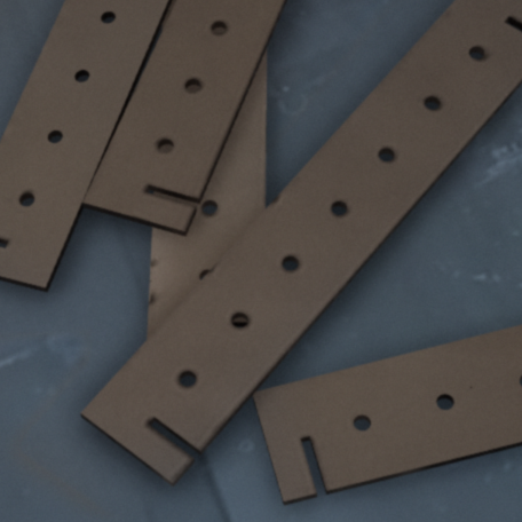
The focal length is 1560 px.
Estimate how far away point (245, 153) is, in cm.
48.7
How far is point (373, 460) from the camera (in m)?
0.434
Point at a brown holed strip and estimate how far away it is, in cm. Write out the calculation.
Pixel: (381, 195)
Endpoints: (286, 185), (370, 258)
Apparent size = sqrt((370 - 286)**2 + (258 - 185)**2) = 111 px
Actual size ~ 3.5 cm
Distance = focal length * actual size / apparent size = 1560 * 3.5 / 111 = 49.2 cm
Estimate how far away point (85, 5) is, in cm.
52.0
